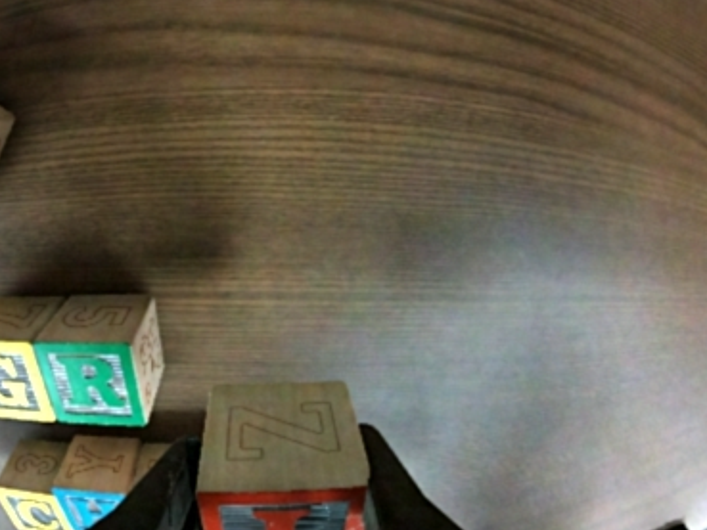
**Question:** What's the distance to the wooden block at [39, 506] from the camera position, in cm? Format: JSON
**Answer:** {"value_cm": 11.5}

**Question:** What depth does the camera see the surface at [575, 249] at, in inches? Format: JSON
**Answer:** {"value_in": 6.0}

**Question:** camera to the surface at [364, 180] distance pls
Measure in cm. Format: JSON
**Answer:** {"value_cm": 12.7}

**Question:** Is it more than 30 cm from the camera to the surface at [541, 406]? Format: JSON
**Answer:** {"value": false}

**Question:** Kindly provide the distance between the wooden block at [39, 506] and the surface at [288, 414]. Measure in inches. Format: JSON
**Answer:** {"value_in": 4.9}

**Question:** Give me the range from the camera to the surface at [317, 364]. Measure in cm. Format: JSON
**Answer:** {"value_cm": 14.7}

